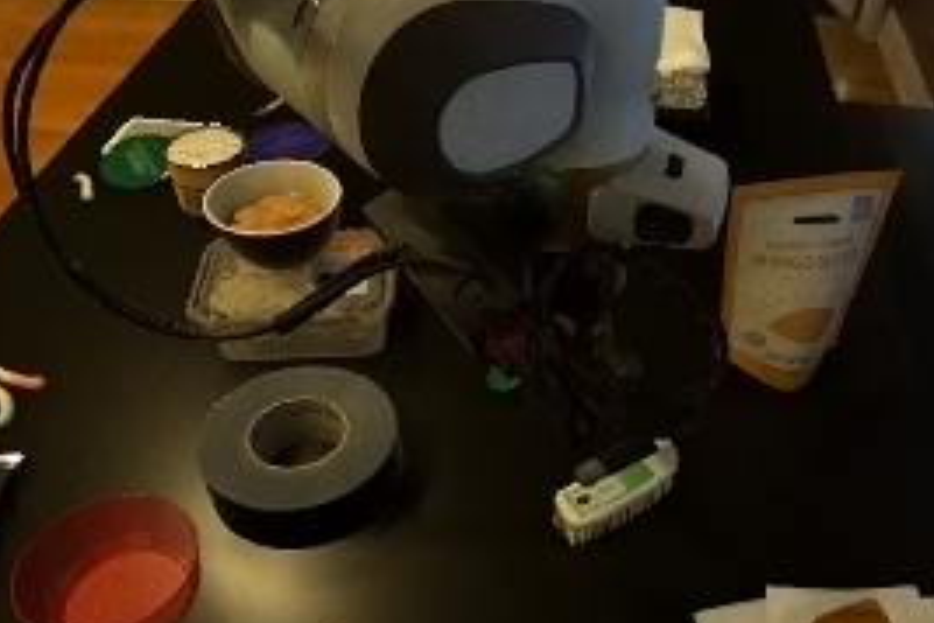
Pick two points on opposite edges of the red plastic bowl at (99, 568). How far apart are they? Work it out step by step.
Physical size ≈ 12.8 cm
Opposite edges: (14, 575), (198, 575)
Size in pixels = 198 - 14 = 184 px
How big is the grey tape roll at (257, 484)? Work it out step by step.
Physical size ≈ 15.3 cm
Opposite edges: (196, 458), (401, 458)
Size in pixels = 401 - 196 = 205 px
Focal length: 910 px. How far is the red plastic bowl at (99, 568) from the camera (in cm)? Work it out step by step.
Depth = focal length × physical size / size in pixels = 910 × 12.8 / 184 = 63.3 cm
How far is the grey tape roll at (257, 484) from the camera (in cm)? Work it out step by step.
Depth = focal length × physical size / size in pixels = 910 × 15.3 / 205 = 67.9 cm
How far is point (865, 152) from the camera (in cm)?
171.8
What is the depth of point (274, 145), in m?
0.98
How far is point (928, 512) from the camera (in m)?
0.74
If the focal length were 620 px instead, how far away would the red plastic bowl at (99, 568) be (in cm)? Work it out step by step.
Depth = focal length × physical size / size in pixels = 620 × 12.8 / 184 = 43.1 cm
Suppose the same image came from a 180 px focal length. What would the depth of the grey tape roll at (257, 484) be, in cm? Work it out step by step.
Depth = focal length × physical size / size in pixels = 180 × 15.3 / 205 = 13.4 cm
